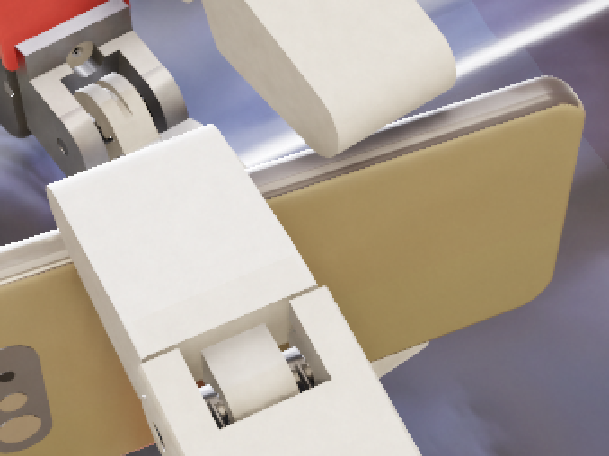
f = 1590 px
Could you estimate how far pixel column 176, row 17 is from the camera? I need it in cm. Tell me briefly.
Maybe 74.6 centimetres.

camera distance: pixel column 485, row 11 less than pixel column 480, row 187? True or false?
False.

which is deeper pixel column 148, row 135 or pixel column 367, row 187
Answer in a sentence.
That's pixel column 148, row 135.

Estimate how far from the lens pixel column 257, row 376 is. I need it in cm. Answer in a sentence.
I'd say 28.4 centimetres.

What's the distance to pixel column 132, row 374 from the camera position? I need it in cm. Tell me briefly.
Approximately 30.1 centimetres.

